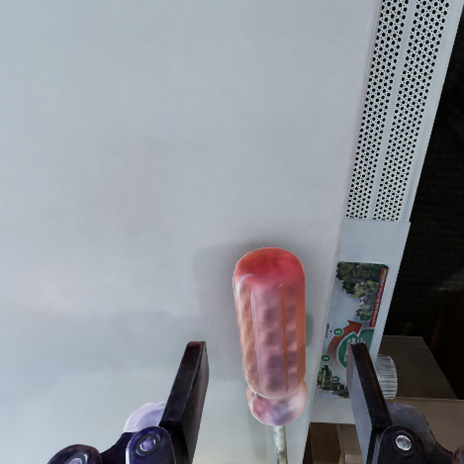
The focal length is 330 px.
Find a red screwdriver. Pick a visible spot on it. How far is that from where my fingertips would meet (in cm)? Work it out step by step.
Where the fingertips would meet: pixel (277, 348), depth ~ 14.4 cm
Red screwdriver: pixel (264, 291), depth ~ 11.5 cm
Ahead = object depth - fingertip depth = 11.5 - 14.4 = -2.9 cm
Right of the fingertips ~ -0.4 cm
Down from the fingertips ~ -3.1 cm
Straight-line distance = sqrt(ahead**2 + right**2 + down**2) = sqrt((-2.9)**2 + (-0.4)**2 + (-3.1)**2) = 4.3 cm
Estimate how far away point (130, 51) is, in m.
0.11
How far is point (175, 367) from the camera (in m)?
0.17
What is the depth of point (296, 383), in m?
0.14
